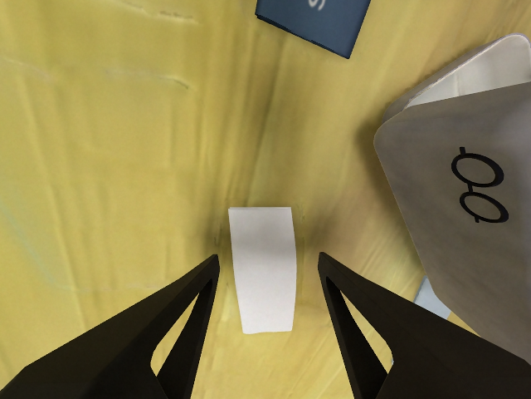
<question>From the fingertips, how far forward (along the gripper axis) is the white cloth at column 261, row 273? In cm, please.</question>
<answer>2.4</answer>
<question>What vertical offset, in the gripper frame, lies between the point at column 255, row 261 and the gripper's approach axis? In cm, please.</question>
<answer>2.2 down</answer>
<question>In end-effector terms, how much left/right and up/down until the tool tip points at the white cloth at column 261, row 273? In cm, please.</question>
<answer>0.5 to the left, 3.7 down</answer>
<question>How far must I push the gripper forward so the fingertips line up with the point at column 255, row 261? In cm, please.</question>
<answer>2.3</answer>
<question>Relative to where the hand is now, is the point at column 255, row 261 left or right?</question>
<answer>left</answer>
